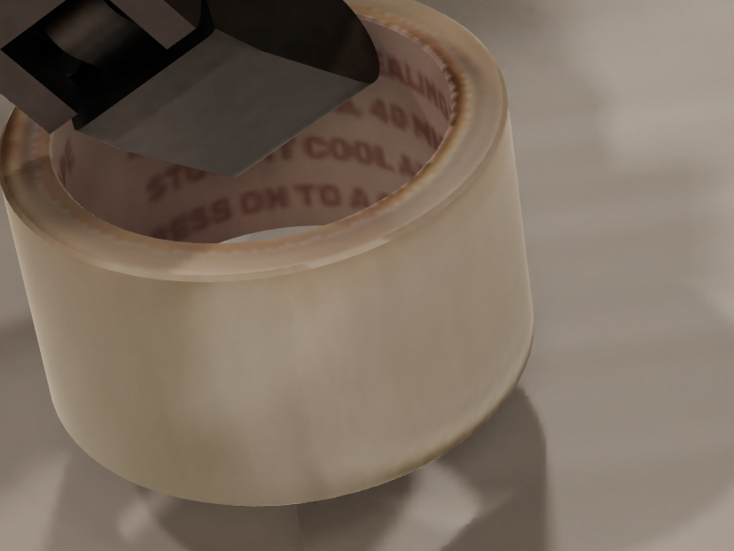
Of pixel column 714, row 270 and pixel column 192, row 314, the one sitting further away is pixel column 714, row 270.
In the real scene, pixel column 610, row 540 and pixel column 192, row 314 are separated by 9.2 cm, point to point.
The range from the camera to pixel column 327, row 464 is 54.4 cm.
